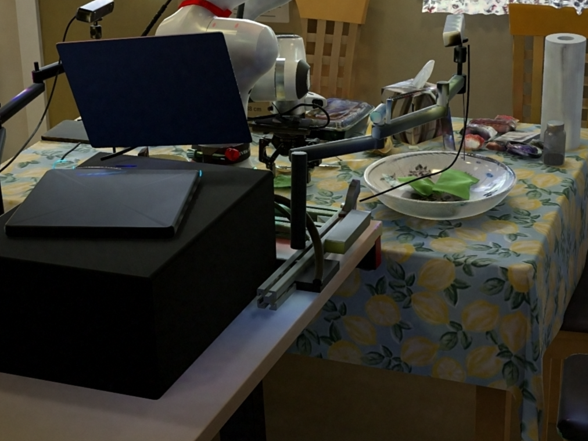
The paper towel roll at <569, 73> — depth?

3.26 meters

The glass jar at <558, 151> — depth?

3.21 meters

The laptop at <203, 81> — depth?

2.38 meters

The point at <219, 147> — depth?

2.65 meters

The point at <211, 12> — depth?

2.62 meters

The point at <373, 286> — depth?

2.82 meters

